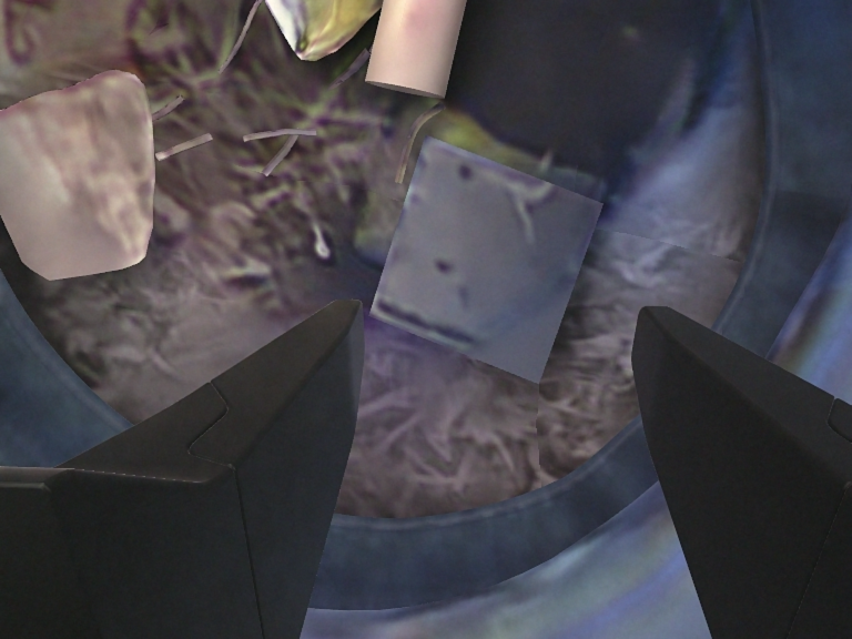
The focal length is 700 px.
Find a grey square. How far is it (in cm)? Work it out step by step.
Location: (495, 225)
Opposite edges: (450, 348), (514, 169)
Apparent size = sqrt((514 - 450)**2 + (348 - 169)**2) = 190 px
True size ~ 9.3 cm
Depth = focal length * true size / apparent size = 700 * 9.3 / 190 = 34.3 cm
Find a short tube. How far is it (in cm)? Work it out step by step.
Location: (404, 40)
Opposite edges: (376, 33), (454, 50)
Apparent size = sqrt((454 - 376)**2 + (50 - 33)**2) = 80 px
True size ~ 3.8 cm
Depth = focal length * true size / apparent size = 700 * 3.8 / 80 = 33.2 cm
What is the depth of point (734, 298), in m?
0.329
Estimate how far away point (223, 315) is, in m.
0.399
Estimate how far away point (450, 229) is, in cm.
34.4
